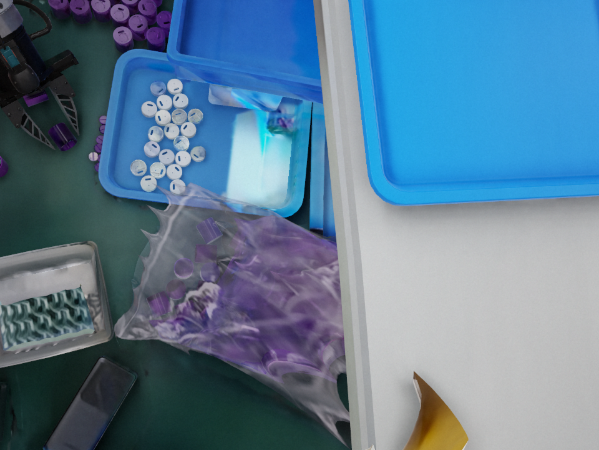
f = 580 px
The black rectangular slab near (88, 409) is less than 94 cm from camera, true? Yes.
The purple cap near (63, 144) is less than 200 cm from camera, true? Yes.
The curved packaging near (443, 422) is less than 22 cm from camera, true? No.
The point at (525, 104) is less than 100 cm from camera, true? Yes.
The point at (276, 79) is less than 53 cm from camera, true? No.
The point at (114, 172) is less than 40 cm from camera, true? No.
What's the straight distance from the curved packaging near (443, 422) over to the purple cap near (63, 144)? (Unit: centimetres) Somewhere around 64.3 cm.
